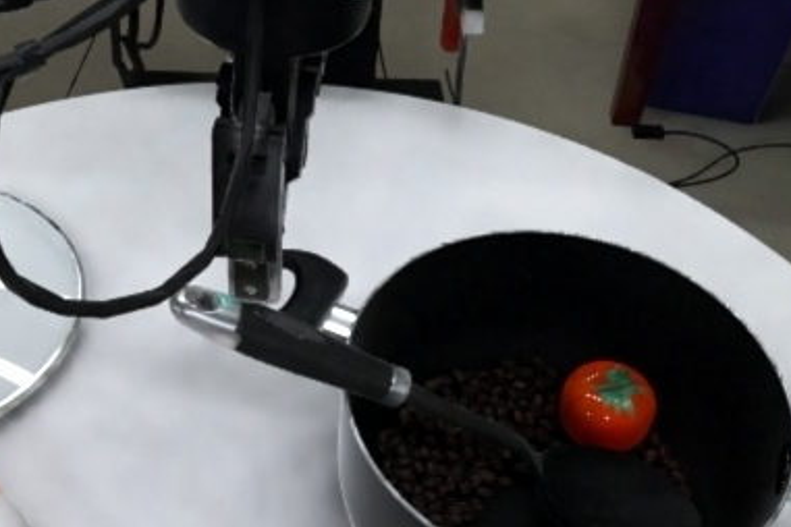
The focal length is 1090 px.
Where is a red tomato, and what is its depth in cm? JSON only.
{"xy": [625, 413], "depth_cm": 65.4}
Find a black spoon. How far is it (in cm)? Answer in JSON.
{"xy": [640, 492], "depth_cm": 65.6}
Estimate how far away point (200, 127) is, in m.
0.882
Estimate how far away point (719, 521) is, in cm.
64.1
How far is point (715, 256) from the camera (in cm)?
83.7
